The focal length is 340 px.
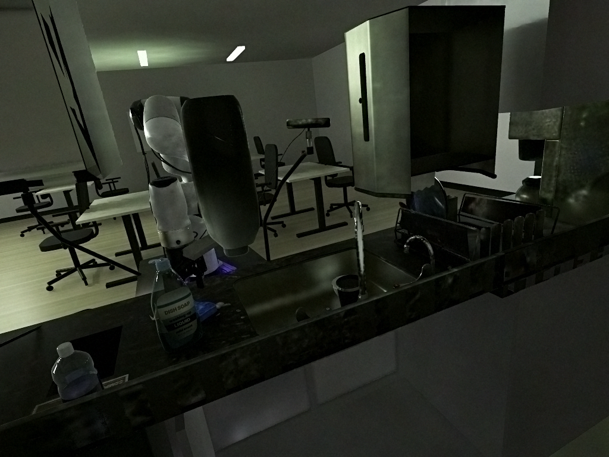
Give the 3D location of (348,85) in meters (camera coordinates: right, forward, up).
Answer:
(0.105, 0.800, 0.340)

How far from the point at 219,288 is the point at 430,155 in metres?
0.793

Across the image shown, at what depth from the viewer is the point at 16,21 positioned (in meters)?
0.655

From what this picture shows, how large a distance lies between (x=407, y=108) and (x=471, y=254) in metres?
0.683

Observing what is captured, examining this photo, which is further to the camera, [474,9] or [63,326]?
[63,326]

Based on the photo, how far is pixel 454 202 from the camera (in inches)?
54.36

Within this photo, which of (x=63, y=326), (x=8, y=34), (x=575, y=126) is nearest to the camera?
(x=8, y=34)

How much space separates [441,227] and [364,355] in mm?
834

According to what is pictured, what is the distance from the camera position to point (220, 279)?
3.974 ft

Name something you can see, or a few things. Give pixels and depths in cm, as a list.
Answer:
- faucet spout (357,225): 80.1 cm
- black dish rack (467,248): 98.6 cm
- clear soap bottle (181,325): 83.2 cm

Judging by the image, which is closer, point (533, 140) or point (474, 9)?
point (474, 9)

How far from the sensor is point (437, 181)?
1064 millimetres

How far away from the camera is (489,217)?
1250mm

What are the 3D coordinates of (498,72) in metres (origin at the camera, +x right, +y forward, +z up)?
(0.442, 0.766, 0.356)

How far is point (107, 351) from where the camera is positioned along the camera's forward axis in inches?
42.75

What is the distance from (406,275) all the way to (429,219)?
0.668ft

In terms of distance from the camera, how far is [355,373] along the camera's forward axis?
162.4 centimetres

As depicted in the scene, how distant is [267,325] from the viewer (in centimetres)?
115.7
